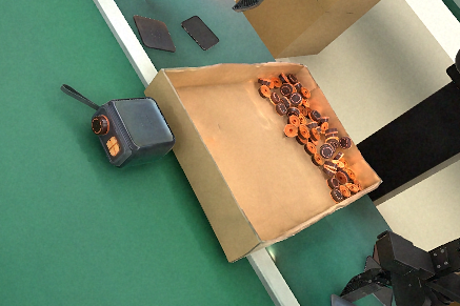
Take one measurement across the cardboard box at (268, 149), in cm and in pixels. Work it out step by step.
Real size: about 32.5 cm
Opposite edges: (225, 63), (308, 226)
Apparent size = sqrt((308 - 225)^2 + (226 - 63)^2) = 183 px
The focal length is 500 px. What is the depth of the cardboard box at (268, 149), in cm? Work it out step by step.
Depth = focal length * real size / apparent size = 500 * 32.5 / 183 = 88.8 cm
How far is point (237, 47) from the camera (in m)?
1.08
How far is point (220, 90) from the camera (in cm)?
93.8
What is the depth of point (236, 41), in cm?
109.6
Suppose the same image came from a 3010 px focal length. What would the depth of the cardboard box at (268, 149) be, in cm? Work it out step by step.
Depth = focal length * real size / apparent size = 3010 * 32.5 / 183 = 534.6 cm
